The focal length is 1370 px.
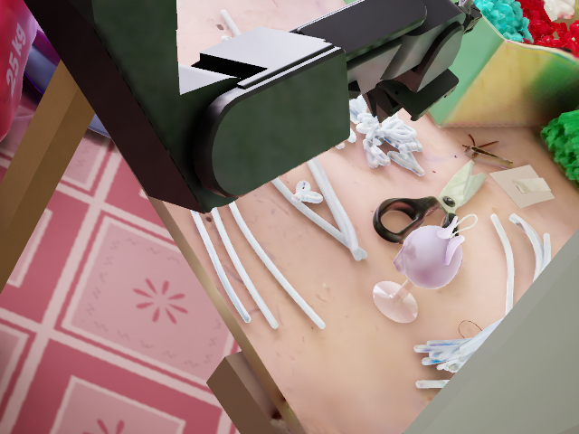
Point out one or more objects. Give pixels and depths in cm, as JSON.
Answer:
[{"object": "white fuzzy craft stem", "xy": [205, 240], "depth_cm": 125.3}, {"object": "round purple ornament", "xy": [419, 259], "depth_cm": 126.1}, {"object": "black handled scissors", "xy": [464, 183], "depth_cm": 150.3}]

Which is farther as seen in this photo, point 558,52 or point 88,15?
point 558,52

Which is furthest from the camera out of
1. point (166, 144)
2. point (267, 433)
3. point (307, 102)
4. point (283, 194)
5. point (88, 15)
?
point (283, 194)

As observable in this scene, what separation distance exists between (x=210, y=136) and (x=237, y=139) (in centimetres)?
2.7

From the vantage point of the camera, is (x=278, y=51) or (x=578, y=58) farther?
(x=578, y=58)

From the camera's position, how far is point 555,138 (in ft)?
5.39

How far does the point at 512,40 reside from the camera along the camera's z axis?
1.50m

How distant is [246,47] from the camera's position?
1.09m

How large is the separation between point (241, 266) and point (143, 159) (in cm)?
24.9

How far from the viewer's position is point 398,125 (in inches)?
59.06

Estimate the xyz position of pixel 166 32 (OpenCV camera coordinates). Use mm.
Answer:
(-86, -129, 957)

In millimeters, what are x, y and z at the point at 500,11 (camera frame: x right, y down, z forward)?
(236, -230, 1531)

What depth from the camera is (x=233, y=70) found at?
1071 millimetres

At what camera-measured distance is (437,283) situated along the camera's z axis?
4.156ft

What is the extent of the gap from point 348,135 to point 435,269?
0.20 meters

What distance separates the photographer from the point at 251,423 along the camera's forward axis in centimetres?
118.5

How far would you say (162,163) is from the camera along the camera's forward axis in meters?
1.01

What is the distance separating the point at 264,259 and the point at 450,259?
17.2cm
